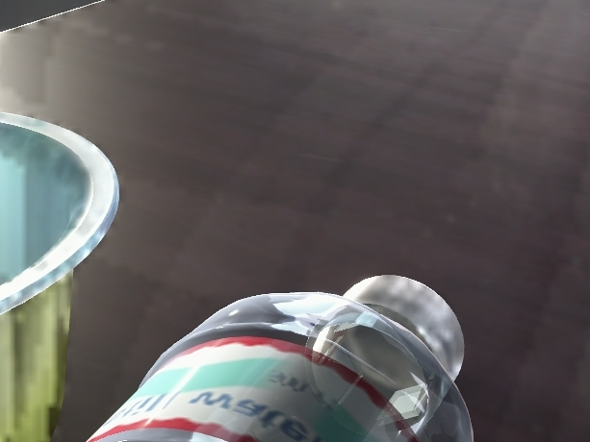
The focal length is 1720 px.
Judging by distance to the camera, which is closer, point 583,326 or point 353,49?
point 583,326

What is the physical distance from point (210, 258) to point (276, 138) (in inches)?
3.72

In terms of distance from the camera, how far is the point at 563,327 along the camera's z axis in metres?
0.431

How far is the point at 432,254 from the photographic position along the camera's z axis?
0.475 meters

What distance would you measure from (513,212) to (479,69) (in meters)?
0.132

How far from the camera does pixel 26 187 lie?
39.8 cm

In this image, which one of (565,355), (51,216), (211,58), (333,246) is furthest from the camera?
(211,58)

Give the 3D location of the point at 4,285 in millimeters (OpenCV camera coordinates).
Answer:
(-55, 12, 326)

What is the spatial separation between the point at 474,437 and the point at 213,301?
3.83 inches

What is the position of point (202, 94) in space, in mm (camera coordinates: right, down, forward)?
(-33, -45, 607)

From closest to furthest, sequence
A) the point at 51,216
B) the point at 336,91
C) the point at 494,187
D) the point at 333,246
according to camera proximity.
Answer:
the point at 51,216 < the point at 333,246 < the point at 494,187 < the point at 336,91

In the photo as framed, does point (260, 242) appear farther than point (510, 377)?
Yes

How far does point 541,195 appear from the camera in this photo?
1.673ft

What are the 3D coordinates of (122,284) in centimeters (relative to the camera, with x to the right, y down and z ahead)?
(-4.7, 1.7, 46.5)

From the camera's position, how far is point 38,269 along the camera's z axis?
1.087ft

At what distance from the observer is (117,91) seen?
24.18 inches

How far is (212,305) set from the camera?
0.452 metres

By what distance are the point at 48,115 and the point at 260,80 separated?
78 mm

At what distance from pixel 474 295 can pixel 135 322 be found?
0.292 feet

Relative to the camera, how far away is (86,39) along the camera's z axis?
2.210 ft

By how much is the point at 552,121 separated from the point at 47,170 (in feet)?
0.750

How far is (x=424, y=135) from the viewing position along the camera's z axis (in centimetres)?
56.1

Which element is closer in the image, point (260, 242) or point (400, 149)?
point (260, 242)
